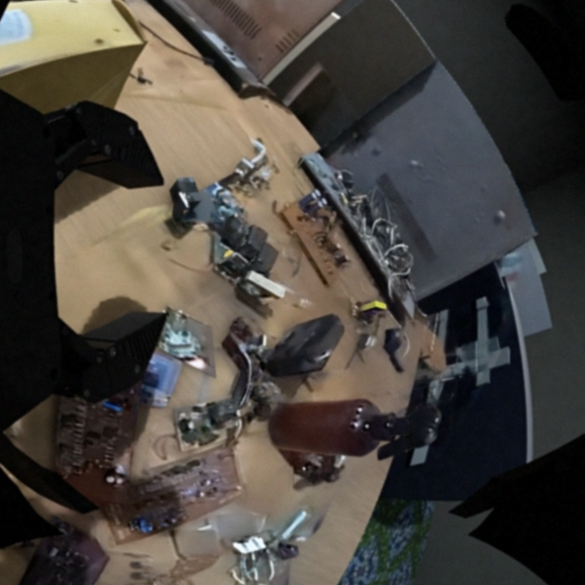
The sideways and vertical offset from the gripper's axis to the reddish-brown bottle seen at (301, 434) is one hundred thirteen millimetres to the right and one hundred ninety-three millimetres down.
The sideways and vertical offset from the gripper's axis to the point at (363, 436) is one hundred sixty-eight millimetres to the right and one hundred seventy millimetres down.
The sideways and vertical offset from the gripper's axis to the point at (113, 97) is seventy-two millimetres to the left and one hundred fifty-two millimetres up.
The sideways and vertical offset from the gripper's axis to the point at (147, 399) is thirty-three millimetres to the left and one hundred thirty-nine millimetres down.
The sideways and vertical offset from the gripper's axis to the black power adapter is one hundred twenty-eight millimetres to the right and one hundred three millimetres down.
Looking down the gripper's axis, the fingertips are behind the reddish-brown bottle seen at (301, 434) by seventy millimetres.
